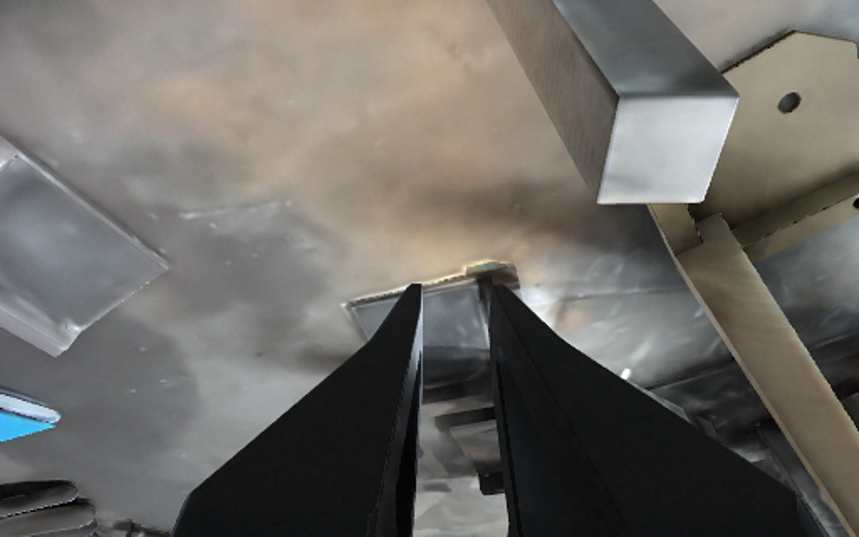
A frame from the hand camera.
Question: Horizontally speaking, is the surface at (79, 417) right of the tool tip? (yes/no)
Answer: No.

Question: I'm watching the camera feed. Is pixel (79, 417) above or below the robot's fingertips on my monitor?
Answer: Below.

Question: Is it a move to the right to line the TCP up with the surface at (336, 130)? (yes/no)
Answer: No.

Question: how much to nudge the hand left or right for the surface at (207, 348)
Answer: Left 16.7cm.

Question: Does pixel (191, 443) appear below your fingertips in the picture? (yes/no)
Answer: Yes.

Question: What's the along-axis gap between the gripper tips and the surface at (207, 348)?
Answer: 16.9cm.

